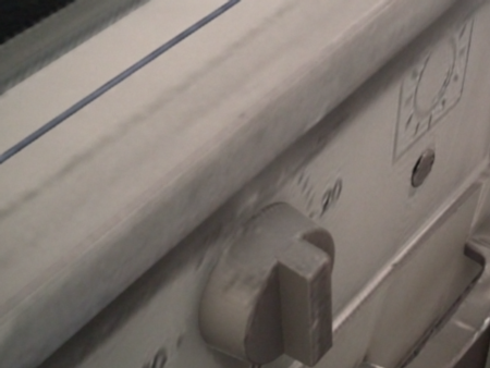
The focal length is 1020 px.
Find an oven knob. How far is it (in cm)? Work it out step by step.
Pixel: (283, 274)
Endpoints: (264, 364), (268, 204)
Size in pixels = sqrt((268 - 264)**2 + (364 - 204)**2) = 160 px
Actual size ~ 4.1 cm
Distance from the camera = focal length * actual size / size in pixels = 1020 * 4.1 / 160 = 26.1 cm
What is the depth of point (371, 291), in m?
0.338
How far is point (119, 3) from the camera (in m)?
0.233
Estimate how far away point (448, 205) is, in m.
0.373
